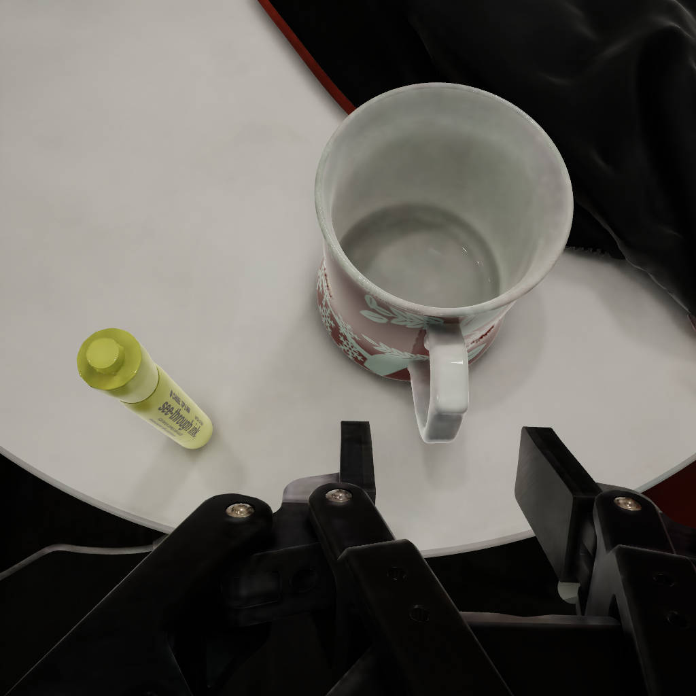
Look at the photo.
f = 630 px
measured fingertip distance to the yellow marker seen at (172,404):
9.8 cm
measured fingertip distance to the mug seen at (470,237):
16.6 cm
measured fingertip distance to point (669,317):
19.8 cm
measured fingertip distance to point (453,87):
14.2 cm
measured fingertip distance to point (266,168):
21.2 cm
